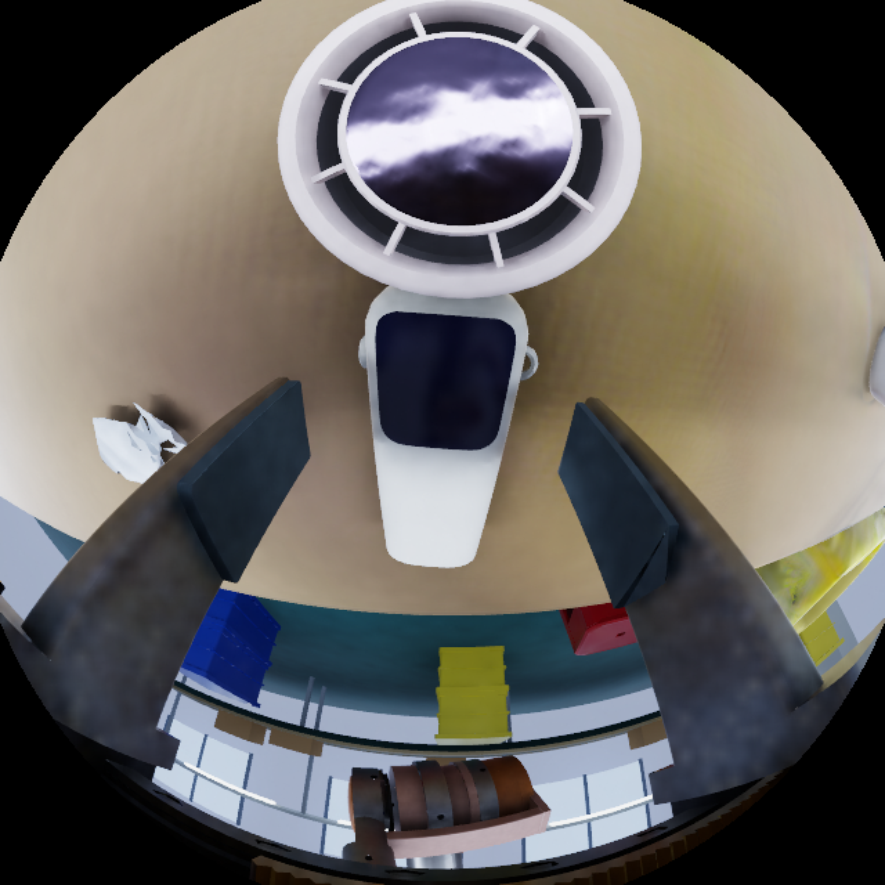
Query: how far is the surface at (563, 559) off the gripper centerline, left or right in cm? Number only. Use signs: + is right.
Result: +6.8
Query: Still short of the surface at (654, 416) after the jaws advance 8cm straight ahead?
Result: No.
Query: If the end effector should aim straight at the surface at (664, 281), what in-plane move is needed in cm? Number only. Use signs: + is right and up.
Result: [+7.7, +4.1]
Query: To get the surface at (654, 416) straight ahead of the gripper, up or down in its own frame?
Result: down
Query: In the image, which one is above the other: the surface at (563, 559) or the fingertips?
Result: The fingertips.
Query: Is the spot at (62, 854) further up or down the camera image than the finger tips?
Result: Down.
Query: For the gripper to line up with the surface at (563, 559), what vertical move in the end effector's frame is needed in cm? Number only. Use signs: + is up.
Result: -10.2
